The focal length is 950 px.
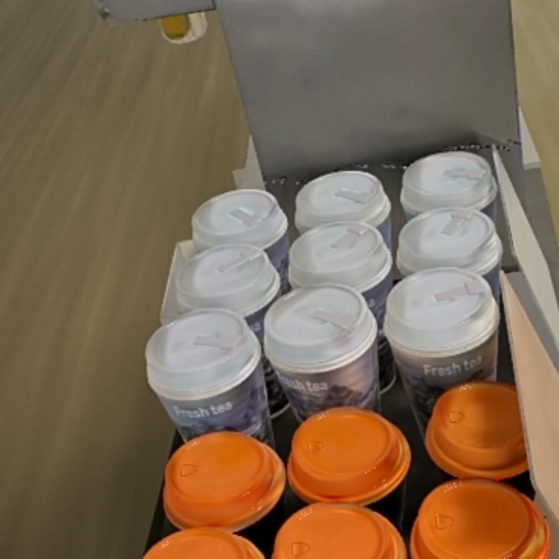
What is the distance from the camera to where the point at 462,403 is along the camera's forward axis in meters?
0.668

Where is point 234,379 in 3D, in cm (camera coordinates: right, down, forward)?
(-3.3, 7.4, 69.9)

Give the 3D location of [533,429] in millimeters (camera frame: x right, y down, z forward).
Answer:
(160, 95, 582)

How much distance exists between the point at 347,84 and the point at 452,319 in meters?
0.290

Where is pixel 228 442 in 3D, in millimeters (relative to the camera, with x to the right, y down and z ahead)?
(-37, 119, 695)

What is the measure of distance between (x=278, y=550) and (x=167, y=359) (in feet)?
0.600

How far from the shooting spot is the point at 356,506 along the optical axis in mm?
614

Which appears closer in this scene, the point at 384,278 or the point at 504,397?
the point at 504,397

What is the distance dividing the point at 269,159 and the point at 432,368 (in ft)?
1.049

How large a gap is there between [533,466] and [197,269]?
36.2 cm

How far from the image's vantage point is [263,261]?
31.18 inches

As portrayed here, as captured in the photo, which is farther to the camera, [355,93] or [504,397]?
[355,93]

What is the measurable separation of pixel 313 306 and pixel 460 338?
119 millimetres

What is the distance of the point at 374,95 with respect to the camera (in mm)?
874

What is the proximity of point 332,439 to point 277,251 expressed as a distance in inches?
9.48

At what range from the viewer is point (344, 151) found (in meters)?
0.909

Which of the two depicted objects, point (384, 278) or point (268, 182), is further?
point (268, 182)

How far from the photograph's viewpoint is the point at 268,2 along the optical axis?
837 mm

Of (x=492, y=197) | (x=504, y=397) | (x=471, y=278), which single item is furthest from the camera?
(x=492, y=197)

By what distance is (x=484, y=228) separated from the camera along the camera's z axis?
764mm

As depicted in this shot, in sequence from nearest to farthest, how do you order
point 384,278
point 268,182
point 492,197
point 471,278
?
point 471,278
point 384,278
point 492,197
point 268,182

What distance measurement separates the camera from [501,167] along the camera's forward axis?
859 mm

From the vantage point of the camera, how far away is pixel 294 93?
88.2cm
